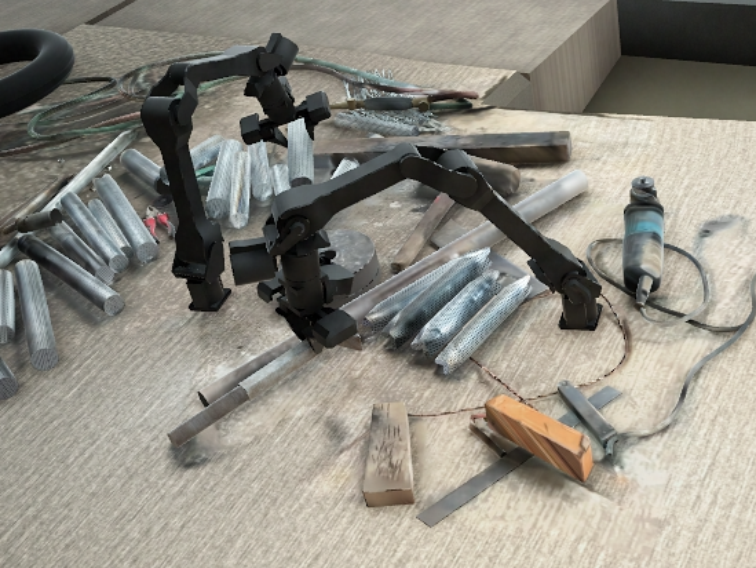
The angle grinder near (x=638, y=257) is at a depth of 6 feet.
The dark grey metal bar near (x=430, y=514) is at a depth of 5 feet.
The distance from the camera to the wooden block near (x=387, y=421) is 6 feet.
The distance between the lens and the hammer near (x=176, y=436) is 5 feet.
